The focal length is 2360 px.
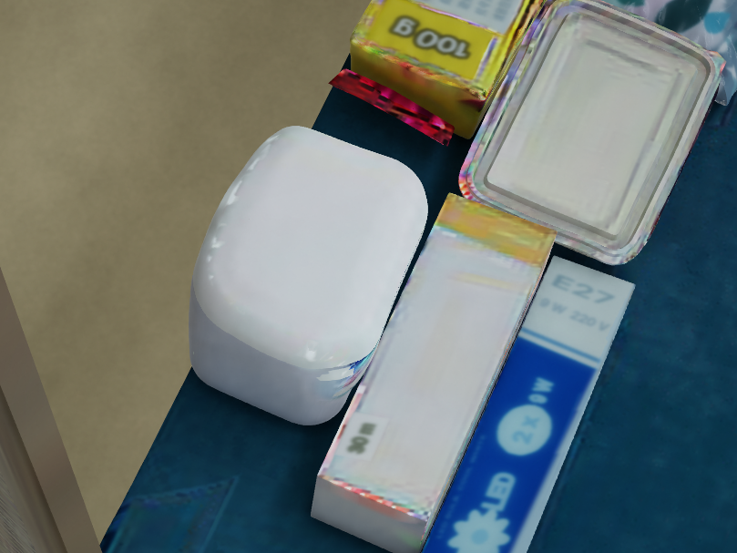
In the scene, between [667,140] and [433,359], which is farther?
[667,140]

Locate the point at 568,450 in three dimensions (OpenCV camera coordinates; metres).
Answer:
(0.124, 0.107, 1.454)

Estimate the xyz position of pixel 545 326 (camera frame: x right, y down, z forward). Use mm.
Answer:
(108, 31, 1446)

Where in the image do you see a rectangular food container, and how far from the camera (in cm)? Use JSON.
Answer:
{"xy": [616, 76], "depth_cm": 151.4}

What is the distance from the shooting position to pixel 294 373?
4.466 feet

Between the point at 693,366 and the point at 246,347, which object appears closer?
the point at 246,347

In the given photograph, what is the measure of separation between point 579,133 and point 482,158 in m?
0.065

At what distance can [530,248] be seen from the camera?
4.717ft

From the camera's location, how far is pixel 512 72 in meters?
1.511

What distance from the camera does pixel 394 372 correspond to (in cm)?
139.2

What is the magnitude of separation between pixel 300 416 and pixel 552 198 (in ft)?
0.688

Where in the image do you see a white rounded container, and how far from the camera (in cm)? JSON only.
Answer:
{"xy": [304, 253], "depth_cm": 136.1}

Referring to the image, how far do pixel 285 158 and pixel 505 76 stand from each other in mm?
216

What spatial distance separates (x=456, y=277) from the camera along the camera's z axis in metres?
1.424

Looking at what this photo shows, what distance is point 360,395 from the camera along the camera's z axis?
1384mm

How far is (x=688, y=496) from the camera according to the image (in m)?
1.448

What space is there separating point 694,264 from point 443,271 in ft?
0.627

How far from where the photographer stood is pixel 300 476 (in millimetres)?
1430
